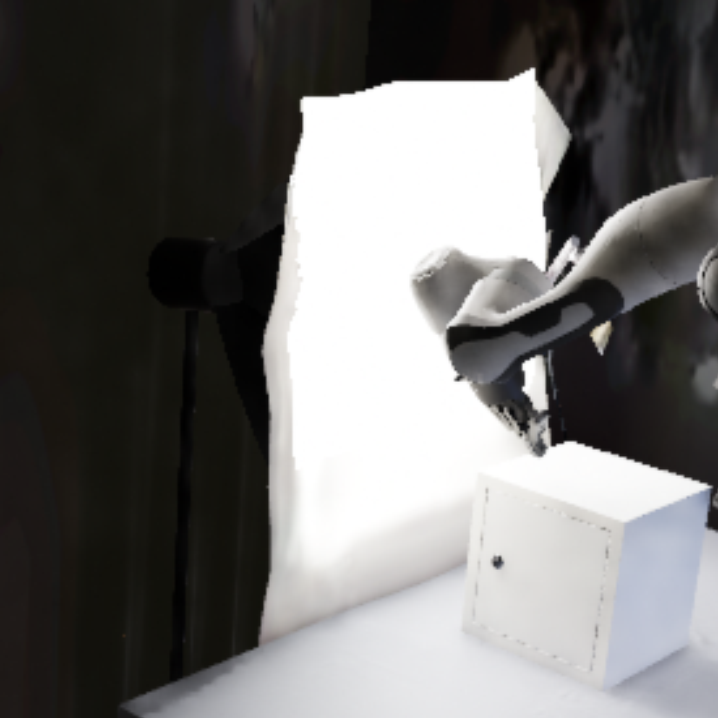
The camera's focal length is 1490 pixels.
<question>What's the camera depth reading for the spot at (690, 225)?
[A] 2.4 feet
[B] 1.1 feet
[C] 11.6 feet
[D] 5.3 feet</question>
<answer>D</answer>
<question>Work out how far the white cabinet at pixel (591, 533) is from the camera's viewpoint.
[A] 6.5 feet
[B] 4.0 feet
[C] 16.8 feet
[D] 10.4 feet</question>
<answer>A</answer>
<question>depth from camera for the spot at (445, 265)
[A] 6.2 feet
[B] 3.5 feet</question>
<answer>A</answer>
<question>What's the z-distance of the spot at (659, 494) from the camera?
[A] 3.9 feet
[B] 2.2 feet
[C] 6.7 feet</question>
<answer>C</answer>
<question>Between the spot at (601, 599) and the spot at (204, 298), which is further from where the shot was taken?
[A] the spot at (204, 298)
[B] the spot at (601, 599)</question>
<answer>A</answer>
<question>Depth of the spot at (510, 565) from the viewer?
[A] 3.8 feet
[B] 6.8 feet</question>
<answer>B</answer>
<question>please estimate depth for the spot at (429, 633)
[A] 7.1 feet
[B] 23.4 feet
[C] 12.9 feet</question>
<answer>A</answer>
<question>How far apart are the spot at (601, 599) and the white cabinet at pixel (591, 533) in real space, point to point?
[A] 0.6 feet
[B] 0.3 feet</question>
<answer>B</answer>
